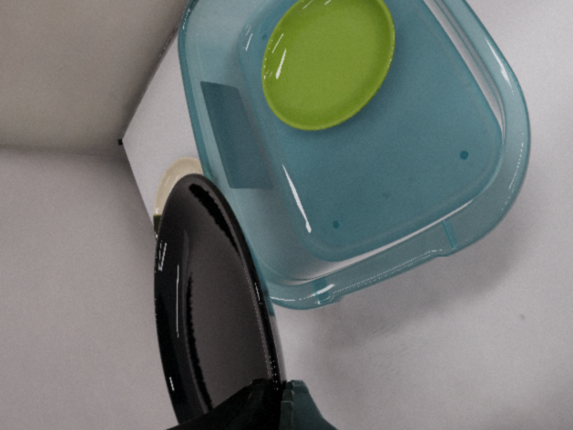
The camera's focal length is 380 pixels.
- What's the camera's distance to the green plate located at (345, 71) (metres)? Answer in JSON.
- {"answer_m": 0.321}
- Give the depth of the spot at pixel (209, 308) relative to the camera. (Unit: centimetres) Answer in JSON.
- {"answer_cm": 16.6}
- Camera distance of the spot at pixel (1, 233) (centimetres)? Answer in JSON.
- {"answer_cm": 42.3}
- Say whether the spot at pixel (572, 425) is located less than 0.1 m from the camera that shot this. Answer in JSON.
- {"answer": false}
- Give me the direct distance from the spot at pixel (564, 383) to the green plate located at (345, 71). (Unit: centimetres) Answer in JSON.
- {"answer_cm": 31.7}
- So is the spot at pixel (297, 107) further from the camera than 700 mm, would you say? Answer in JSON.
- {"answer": false}
